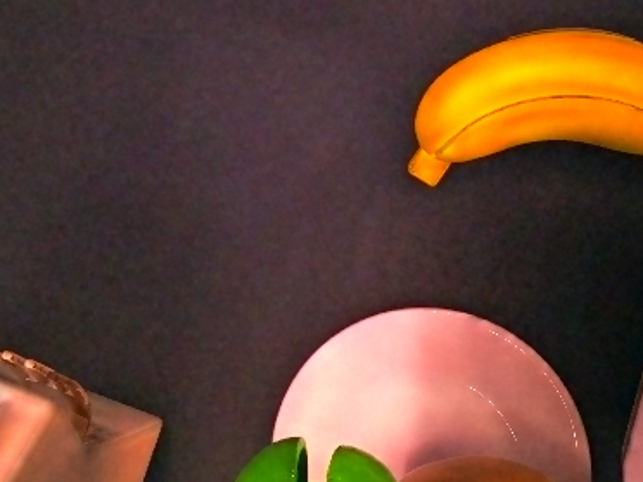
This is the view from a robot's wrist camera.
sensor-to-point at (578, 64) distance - 23.5 centimetres
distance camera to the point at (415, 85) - 27.5 centimetres
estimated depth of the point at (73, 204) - 28.7 centimetres
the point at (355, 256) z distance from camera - 27.4 centimetres
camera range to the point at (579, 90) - 23.5 centimetres
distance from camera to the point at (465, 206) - 27.0 centimetres
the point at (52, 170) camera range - 28.8 centimetres
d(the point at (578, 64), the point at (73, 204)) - 17.9 centimetres
